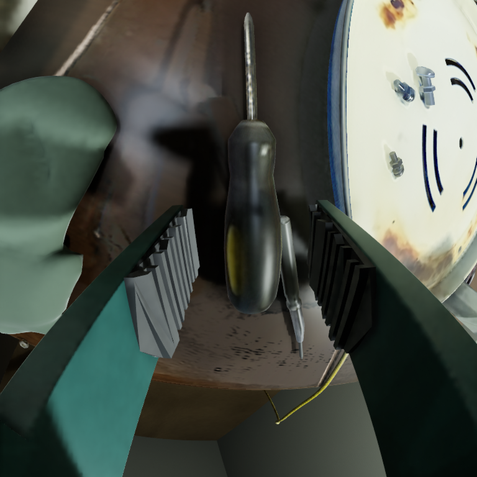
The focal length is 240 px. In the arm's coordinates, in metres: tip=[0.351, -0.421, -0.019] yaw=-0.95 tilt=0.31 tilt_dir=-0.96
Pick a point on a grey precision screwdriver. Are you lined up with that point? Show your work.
Grey precision screwdriver: at (291, 273)
Going straight down, the gripper lands at: (239, 221)
Offset right in the picture: about 0.032 m
Offset up in the picture: about -0.039 m
Picture right, in the arm's axes = (cos(yaw), sin(yaw)) = (cos(-0.95), sin(-0.95)) = (0.582, -0.813)
Picture up, in the arm's axes = (-sin(yaw), cos(yaw)) = (0.813, 0.582)
Move = offset right * picture right + offset up * picture up = 0.032 * (0.582, -0.813) + (-0.039) * (0.813, 0.582) = (-0.013, -0.049) m
Target = tip + move = (0.351, -0.421) + (-0.013, -0.049) = (0.338, -0.470) m
Length of the move = sqrt((-0.013)^2 + (-0.049)^2) = 0.051 m
Lined up (within 0.02 m)? 0.051 >= 0.02, so no
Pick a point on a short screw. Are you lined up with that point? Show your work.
Short screw: at (410, 96)
Going straight down, the gripper lands at: (239, 221)
Offset right in the picture: about 0.089 m
Offset up in the picture: about 0.059 m
Picture right, in the arm's axes = (cos(yaw), sin(yaw)) = (cos(-0.95), sin(-0.95)) = (0.582, -0.813)
Picture up, in the arm's axes = (-sin(yaw), cos(yaw)) = (0.813, 0.582)
Move = offset right * picture right + offset up * picture up = 0.089 * (0.582, -0.813) + 0.059 * (0.813, 0.582) = (0.100, -0.038) m
Target = tip + move = (0.351, -0.421) + (0.100, -0.038) = (0.451, -0.459) m
Length of the move = sqrt(0.100^2 + (-0.038)^2) = 0.107 m
Lined up (within 0.02 m)? 0.107 >= 0.02, so no
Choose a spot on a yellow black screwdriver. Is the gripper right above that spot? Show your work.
Yellow black screwdriver: at (243, 231)
Going straight down, the gripper lands at: (239, 221)
Offset right in the picture: about 0.002 m
Offset up in the picture: about -0.004 m
Picture right, in the arm's axes = (cos(yaw), sin(yaw)) = (cos(-0.95), sin(-0.95)) = (0.582, -0.813)
Picture up, in the arm's axes = (-sin(yaw), cos(yaw)) = (0.813, 0.582)
Move = offset right * picture right + offset up * picture up = 0.002 * (0.582, -0.813) + (-0.004) * (0.813, 0.582) = (-0.002, -0.004) m
Target = tip + move = (0.351, -0.421) + (-0.002, -0.004) = (0.349, -0.425) m
Length of the move = sqrt((-0.002)^2 + (-0.004)^2) = 0.004 m
Lined up (within 0.02 m)? 0.004 < 0.02, so yes
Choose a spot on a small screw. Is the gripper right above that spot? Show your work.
Small screw: at (424, 71)
Going straight down, the gripper lands at: (239, 221)
Offset right in the picture: about 0.105 m
Offset up in the picture: about 0.078 m
Picture right, in the arm's axes = (cos(yaw), sin(yaw)) = (cos(-0.95), sin(-0.95)) = (0.582, -0.813)
Picture up, in the arm's axes = (-sin(yaw), cos(yaw)) = (0.813, 0.582)
Move = offset right * picture right + offset up * picture up = 0.105 * (0.582, -0.813) + 0.078 * (0.813, 0.582) = (0.125, -0.040) m
Target = tip + move = (0.351, -0.421) + (0.125, -0.040) = (0.476, -0.461) m
Length of the move = sqrt(0.125^2 + (-0.040)^2) = 0.131 m
Lined up (within 0.02 m)? 0.131 >= 0.02, so no
